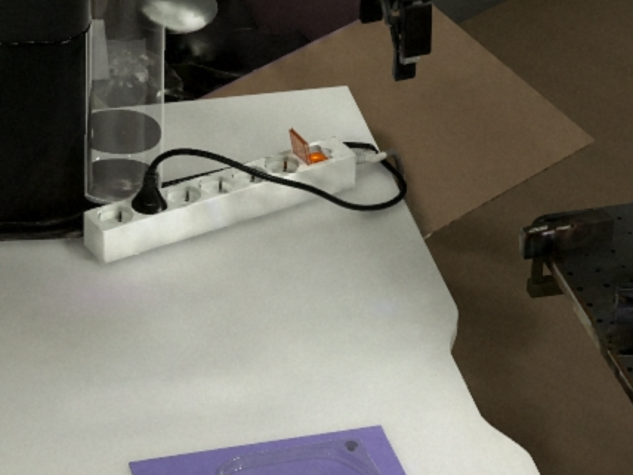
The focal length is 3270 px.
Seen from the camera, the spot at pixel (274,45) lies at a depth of 467 centimeters.
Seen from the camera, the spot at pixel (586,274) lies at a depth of 346 centimeters.
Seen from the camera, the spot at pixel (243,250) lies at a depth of 354 centimeters.
